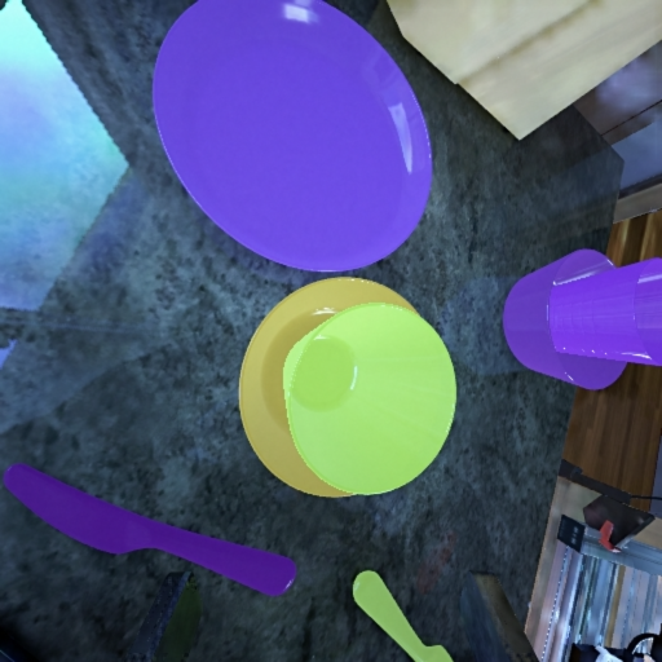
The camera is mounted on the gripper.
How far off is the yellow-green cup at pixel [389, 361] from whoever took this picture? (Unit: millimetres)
approximately 151 mm
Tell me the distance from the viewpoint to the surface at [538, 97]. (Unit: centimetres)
approximately 22.0 cm
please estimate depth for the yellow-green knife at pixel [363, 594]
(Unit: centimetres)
approximately 17.9 cm
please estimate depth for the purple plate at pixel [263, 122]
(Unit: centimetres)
approximately 17.4 cm
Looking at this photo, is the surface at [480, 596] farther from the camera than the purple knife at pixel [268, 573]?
no
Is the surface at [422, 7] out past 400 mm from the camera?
no
